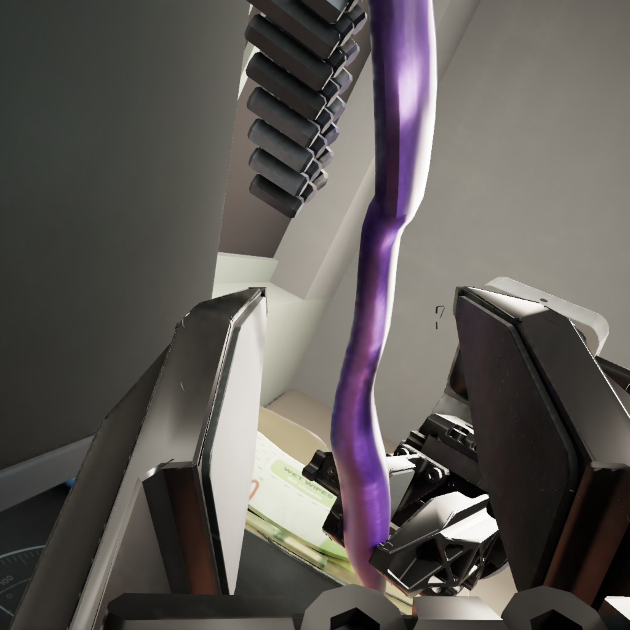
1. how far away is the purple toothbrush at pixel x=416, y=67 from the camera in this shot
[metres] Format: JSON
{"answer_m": 0.060}
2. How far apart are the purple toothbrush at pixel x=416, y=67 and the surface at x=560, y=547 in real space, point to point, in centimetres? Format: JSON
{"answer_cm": 5.4}
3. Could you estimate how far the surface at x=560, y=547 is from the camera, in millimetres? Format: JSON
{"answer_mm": 64}
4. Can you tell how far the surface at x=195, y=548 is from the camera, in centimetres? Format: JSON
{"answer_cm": 6.4}
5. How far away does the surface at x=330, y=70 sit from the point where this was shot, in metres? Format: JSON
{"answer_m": 0.064}
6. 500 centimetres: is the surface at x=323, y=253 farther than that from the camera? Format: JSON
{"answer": false}
